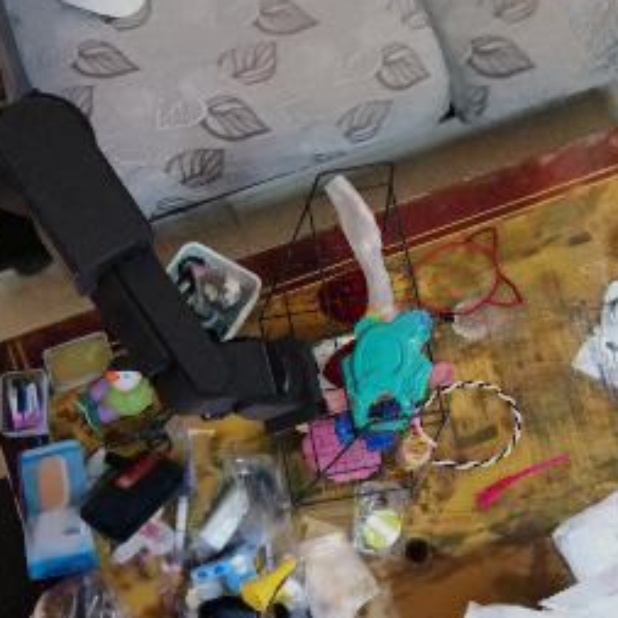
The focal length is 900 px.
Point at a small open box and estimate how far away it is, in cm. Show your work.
Location: (32, 399)
Endpoints: (24, 371), (24, 434)
Size in the image = 434 - 371 = 63 px
Physical size: about 9.8 cm
Depth = focal length * physical size / size in the image = 900 * 9.8 / 63 = 140.0 cm
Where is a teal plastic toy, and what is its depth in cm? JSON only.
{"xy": [382, 350], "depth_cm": 94.3}
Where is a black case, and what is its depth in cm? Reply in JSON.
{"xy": [111, 509], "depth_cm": 122.5}
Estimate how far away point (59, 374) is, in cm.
136.2
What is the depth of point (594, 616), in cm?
104.5
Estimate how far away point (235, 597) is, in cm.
125.2
